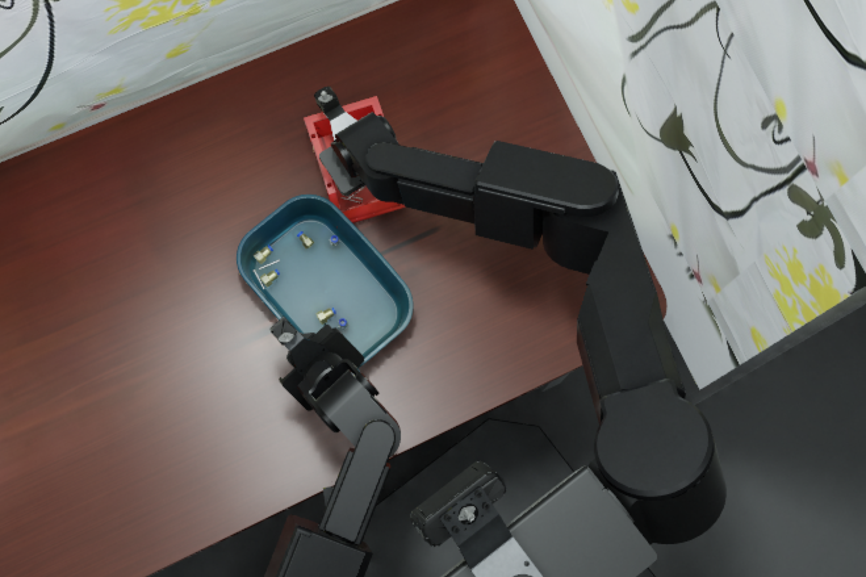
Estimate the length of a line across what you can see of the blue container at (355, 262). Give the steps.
Actual size ~ 24.5 cm
Edge pixels: (268, 216), (383, 348)
Apparent size = sqrt((383 - 268)**2 + (348 - 216)**2) = 175 px
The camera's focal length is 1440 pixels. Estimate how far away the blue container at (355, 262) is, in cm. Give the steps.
Depth = focal length * actual size / apparent size = 1440 * 24.5 / 175 = 201.6 cm
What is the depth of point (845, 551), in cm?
265.5
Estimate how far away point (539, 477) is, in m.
2.446
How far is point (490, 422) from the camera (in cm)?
247.4
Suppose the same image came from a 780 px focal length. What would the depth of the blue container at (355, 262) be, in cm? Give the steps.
Depth = focal length * actual size / apparent size = 780 * 24.5 / 175 = 109.2 cm
